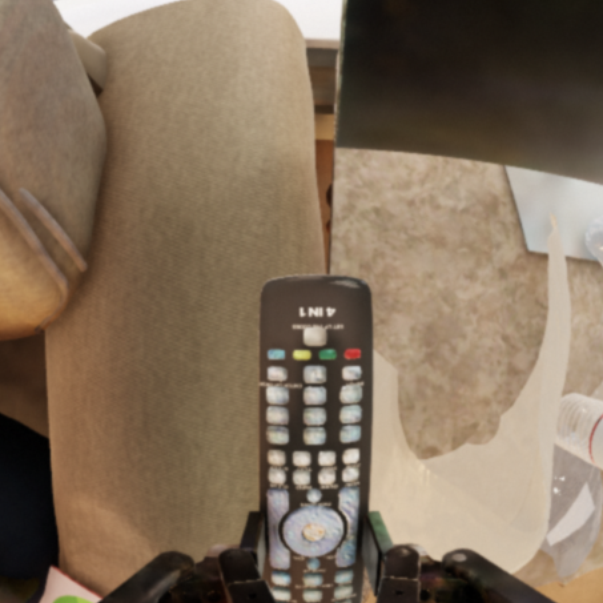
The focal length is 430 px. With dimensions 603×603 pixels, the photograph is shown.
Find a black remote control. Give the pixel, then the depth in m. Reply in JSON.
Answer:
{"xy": [305, 423], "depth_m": 0.159}

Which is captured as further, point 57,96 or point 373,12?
point 57,96

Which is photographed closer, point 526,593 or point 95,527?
point 526,593

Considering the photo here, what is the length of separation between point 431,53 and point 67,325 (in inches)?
12.45

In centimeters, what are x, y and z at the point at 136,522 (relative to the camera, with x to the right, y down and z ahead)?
(-13.0, 17.0, 28.6)

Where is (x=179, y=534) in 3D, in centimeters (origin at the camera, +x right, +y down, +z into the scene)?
(-9.5, 17.9, 28.8)

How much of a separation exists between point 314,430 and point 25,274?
0.703 feet

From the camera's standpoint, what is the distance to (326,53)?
59.3cm

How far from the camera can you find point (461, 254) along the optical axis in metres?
0.436

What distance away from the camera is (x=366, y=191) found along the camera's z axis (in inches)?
17.42

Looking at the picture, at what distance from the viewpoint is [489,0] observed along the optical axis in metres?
0.129

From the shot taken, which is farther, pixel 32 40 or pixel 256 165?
pixel 256 165

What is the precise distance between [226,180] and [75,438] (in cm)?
23.8

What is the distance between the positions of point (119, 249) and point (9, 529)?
0.284 metres

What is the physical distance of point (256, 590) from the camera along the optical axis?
98 millimetres

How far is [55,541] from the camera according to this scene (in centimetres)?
32.5

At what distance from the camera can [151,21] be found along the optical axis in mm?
324

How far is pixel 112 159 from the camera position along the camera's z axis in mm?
305
